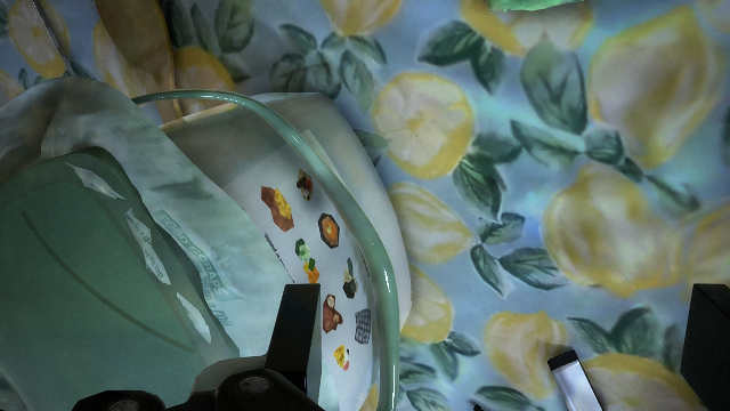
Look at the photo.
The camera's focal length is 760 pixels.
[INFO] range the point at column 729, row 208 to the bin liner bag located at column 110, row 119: 33.8 cm.
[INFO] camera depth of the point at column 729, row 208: 42.9 cm.
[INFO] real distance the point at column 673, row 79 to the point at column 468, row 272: 20.0 cm.
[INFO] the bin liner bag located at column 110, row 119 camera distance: 37.4 cm.
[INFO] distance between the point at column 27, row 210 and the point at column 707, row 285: 33.3 cm.
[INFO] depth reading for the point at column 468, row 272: 54.7 cm.
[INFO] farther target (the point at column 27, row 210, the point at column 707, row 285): The point at column 27, row 210.
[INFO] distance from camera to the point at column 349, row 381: 48.8 cm.
